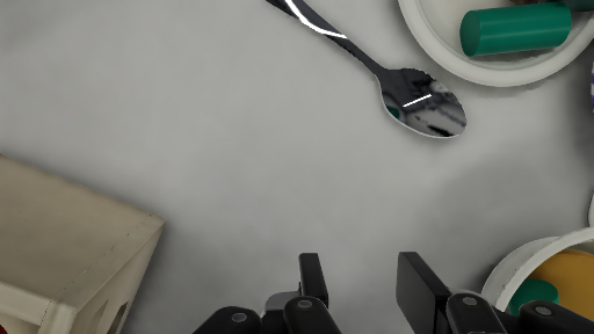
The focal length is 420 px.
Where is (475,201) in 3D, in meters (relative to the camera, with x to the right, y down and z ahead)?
(0.130, 0.025, 0.309)

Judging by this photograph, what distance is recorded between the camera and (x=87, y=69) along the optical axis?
0.279m

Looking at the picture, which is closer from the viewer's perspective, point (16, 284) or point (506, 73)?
point (16, 284)

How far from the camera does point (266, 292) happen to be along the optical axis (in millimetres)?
305

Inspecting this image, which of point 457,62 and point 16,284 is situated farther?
point 457,62

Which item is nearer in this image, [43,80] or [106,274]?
[106,274]

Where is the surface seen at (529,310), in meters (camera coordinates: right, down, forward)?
(0.064, 0.040, 0.117)

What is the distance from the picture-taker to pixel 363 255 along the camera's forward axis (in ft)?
1.009

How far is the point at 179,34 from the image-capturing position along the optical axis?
0.281 m

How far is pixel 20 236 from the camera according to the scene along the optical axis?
7.38 inches

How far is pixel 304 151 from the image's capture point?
0.296 m

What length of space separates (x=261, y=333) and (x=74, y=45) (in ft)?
0.807

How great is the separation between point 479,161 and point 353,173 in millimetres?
93

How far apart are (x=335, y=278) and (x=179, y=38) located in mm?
199

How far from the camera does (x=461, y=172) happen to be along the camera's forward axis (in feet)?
1.004

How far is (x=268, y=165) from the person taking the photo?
0.968 ft

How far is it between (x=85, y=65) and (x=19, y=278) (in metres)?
0.167
